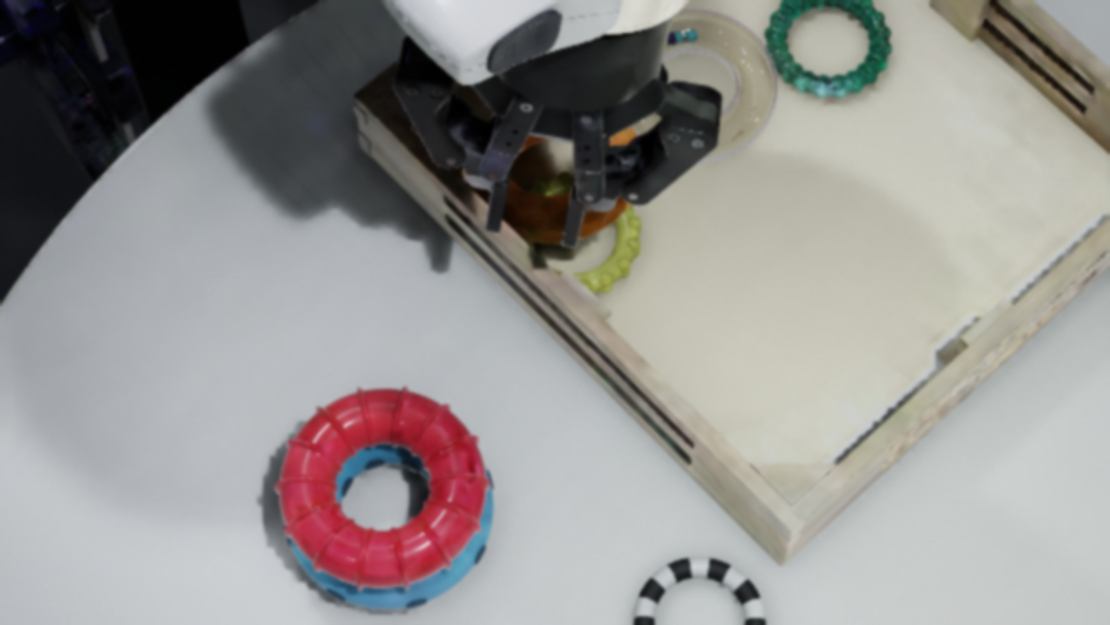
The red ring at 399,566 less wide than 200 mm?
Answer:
Yep
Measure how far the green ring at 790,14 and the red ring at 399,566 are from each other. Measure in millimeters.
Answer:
365 mm
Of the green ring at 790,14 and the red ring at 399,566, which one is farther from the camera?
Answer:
The green ring
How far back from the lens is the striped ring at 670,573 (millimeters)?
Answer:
1119 mm
